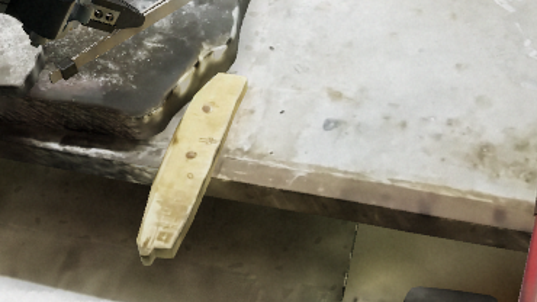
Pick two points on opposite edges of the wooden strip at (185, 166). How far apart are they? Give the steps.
True size ≈ 3.7 cm
Endpoints: (162, 157), (210, 177)
Size in the image = sqrt((210 - 162)^2 + (177 - 157)^2) = 52 px
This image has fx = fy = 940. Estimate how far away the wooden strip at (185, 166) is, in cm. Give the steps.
Distance = focal length * true size / size in the image = 940 * 3.7 / 52 = 66.9 cm
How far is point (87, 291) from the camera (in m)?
0.73
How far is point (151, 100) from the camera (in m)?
0.65
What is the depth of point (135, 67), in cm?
66.3
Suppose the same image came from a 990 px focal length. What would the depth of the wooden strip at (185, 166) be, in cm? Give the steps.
Distance = focal length * true size / size in the image = 990 * 3.7 / 52 = 70.4 cm
